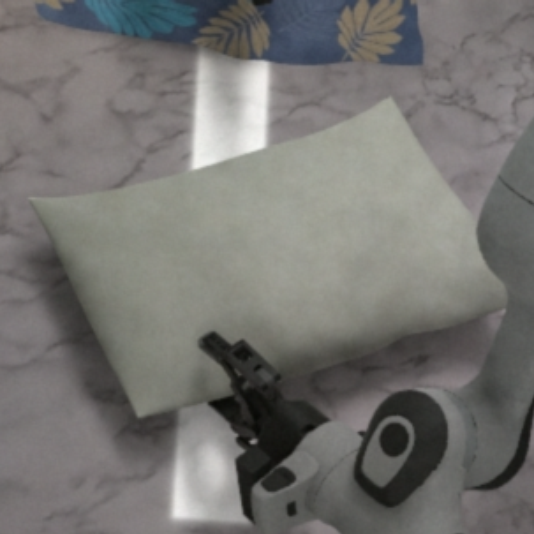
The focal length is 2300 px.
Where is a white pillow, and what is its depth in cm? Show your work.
Location: (168, 251)
Endpoints: (83, 309), (463, 203)
Span in the image = sqrt((463 - 83)^2 + (309 - 203)^2) = 395 px
Real span ≈ 42.1 cm
Depth = focal length * real span / span in the image = 2300 * 42.1 / 395 = 245.1 cm
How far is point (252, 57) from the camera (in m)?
2.577
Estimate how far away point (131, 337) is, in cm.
231.6
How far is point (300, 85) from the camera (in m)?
2.575
